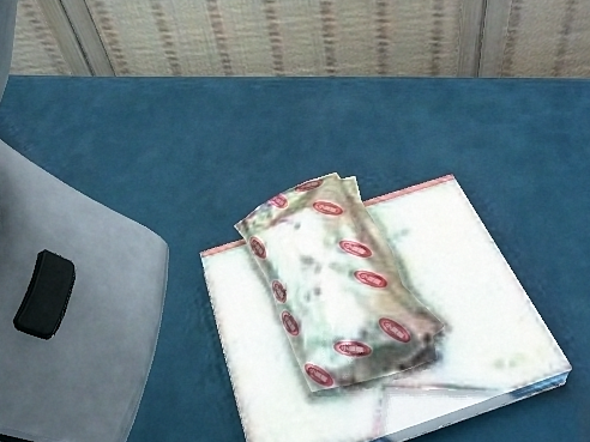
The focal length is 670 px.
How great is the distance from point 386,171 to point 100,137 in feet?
0.870

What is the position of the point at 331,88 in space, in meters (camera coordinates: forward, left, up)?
(0.620, -0.034, 0.123)

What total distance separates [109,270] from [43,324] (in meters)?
0.024

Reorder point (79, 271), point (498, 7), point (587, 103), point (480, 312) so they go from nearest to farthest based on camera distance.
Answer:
point (79, 271), point (480, 312), point (587, 103), point (498, 7)

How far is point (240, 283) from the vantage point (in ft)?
1.561

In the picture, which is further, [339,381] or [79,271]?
[339,381]

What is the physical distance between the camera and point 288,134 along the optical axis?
1.936 ft

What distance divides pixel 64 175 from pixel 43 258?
18.09 inches

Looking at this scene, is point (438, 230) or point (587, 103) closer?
point (438, 230)

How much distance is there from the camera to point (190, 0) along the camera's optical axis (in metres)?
0.728

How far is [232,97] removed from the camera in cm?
62.9

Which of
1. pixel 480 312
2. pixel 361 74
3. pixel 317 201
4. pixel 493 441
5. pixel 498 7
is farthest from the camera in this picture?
pixel 361 74

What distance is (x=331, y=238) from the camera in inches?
17.77

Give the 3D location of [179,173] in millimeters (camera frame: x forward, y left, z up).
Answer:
(579, 99, 41)

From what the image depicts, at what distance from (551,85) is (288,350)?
13.41 inches

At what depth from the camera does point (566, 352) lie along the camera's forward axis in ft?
1.434

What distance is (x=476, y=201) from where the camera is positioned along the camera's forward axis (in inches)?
20.49

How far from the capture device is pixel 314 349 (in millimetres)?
412

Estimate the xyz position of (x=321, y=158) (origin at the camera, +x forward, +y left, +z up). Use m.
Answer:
(0.568, -0.023, 0.053)

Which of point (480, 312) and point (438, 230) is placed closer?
point (480, 312)

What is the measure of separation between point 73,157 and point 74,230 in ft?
1.516

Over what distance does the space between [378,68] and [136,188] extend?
0.352m

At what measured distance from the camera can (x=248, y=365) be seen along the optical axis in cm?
43.6
